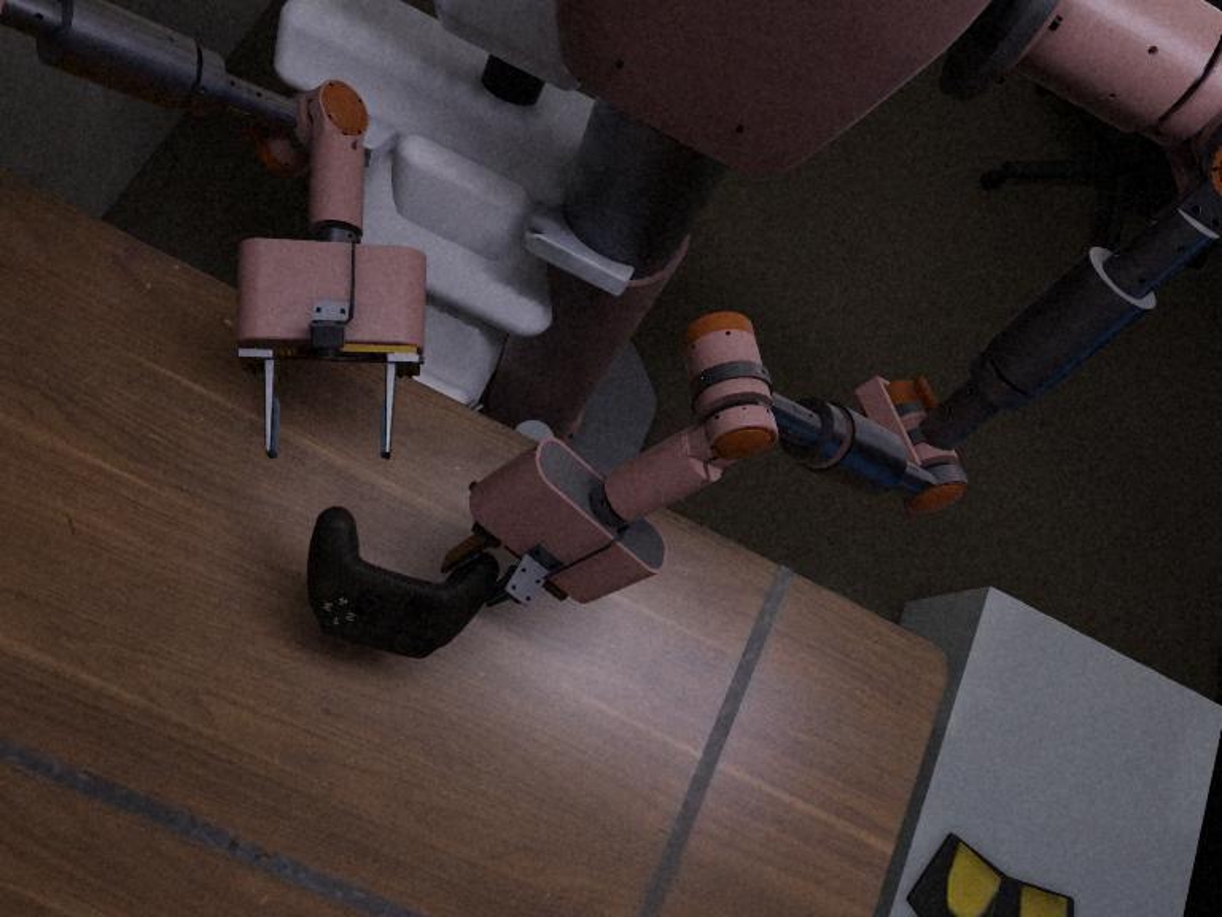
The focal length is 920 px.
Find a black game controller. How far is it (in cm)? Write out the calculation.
Pixel: (389, 600)
Opposite edges: (307, 562), (475, 615)
Apparent span = √((475 − 307)² + (615 − 562)²) = 176 px
Actual span ≈ 14.8 cm
Depth = focal length × actual span ÷ apparent span = 920 × 14.8 ÷ 176 = 77.4 cm
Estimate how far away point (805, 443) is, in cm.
72.0
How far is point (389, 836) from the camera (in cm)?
85.5
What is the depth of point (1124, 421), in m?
2.226
